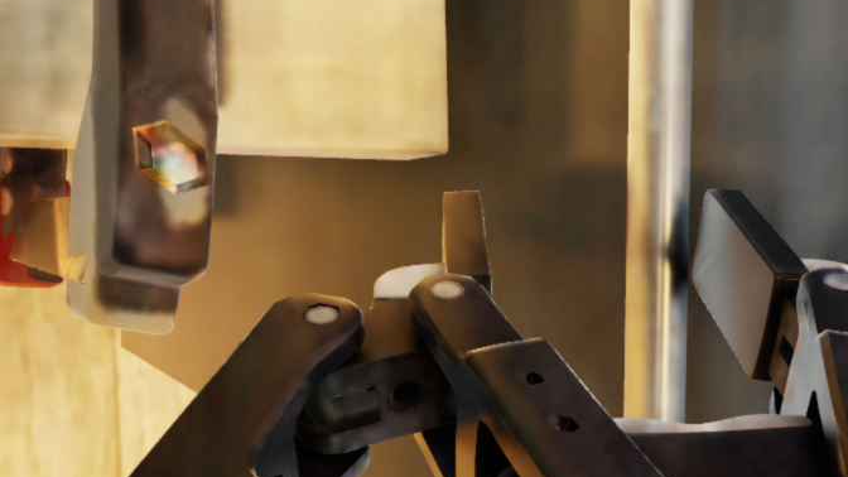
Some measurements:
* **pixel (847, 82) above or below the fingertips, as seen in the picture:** above
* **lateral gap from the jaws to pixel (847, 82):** 2.1 in right
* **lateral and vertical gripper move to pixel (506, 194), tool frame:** 0.3 in left and 1.3 in down
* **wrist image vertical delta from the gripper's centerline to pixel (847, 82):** 1.1 in up
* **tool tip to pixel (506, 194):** 3.9 in
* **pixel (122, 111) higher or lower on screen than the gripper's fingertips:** higher
